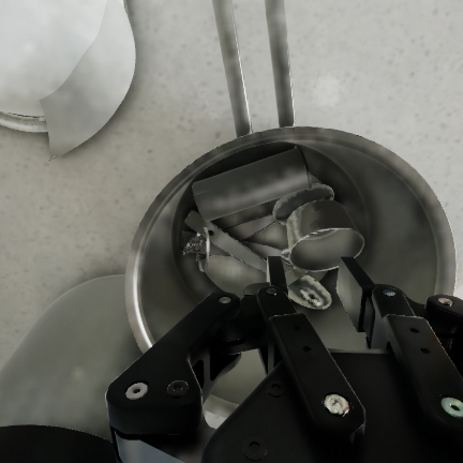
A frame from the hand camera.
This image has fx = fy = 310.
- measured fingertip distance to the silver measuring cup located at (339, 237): 9.2 cm
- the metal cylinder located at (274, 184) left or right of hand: Left
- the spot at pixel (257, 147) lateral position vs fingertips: Left by 2.7 cm
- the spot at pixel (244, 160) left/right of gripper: Left
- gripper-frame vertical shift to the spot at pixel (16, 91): Up by 9.3 cm
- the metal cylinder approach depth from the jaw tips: 5.9 cm
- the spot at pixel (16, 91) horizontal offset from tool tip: Left by 15.2 cm
